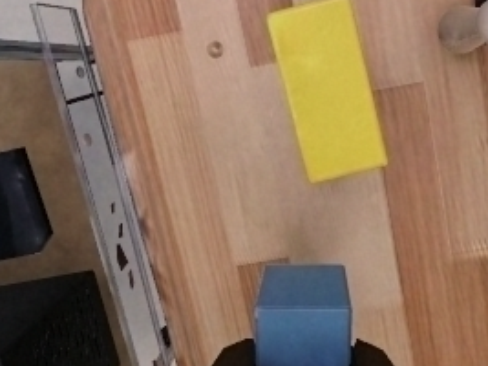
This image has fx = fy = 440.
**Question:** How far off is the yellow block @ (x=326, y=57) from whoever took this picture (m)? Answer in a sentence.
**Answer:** The yellow block @ (x=326, y=57) appears at a camera distance of 0.146m.

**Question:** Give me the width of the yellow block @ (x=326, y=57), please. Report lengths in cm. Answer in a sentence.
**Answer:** The yellow block @ (x=326, y=57) is approximately 2.8cm in width.

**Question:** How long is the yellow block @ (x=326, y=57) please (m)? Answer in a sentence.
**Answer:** Judging from the image, the yellow block @ (x=326, y=57) is about 0.059m long.

